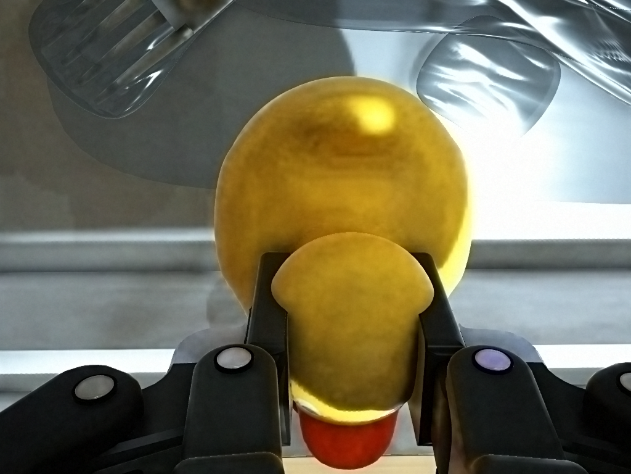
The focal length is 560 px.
- Find the distance between the surface at (262, 117) and the camera. Write numbers in words.
- one hundred eighteen millimetres
- The surface at (435, 144) nearer to the lens than the surface at (283, 362)?
- no
- In the actual world, the yellow duck toy located at (326, 178) is how far from the surface at (435, 144)? Write numbers in words.
- twenty-four millimetres
- the camera and the yellow duck toy located at (326, 178) more than 70 millimetres apart?
- yes
- How much farther than the surface at (437, 198) is the surface at (599, 301) from the camera? Write numbers in words.
- eighty-three millimetres
- what's the real distance the surface at (447, 389) to the surface at (368, 350)
Write numbers in words.
- seventeen millimetres
- Estimate depth: the surface at (447, 389). Write numbers in words.
- eighty millimetres
